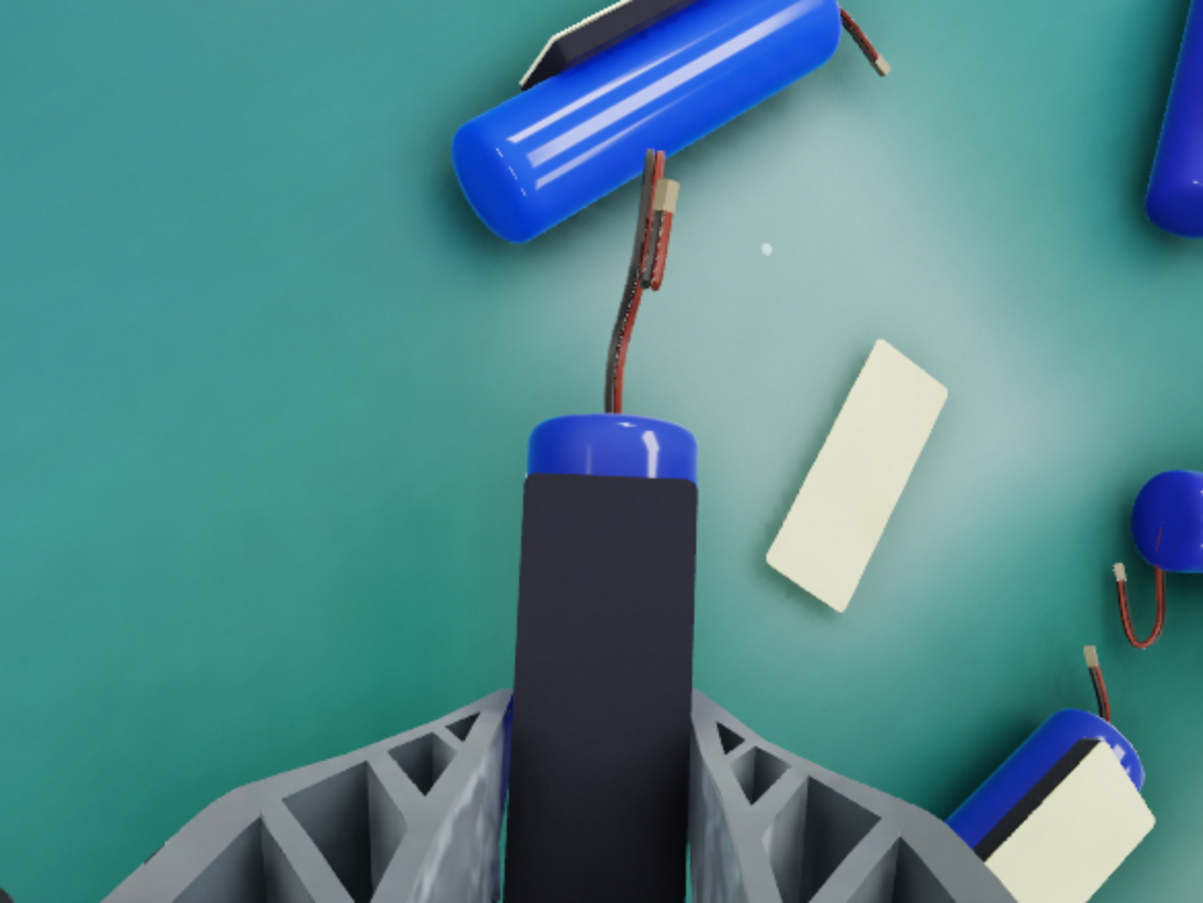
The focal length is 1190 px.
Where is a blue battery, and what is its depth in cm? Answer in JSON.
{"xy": [635, 91], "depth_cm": 16.5}
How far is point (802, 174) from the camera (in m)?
0.197
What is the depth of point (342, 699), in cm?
15.7
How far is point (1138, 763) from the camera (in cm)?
18.5
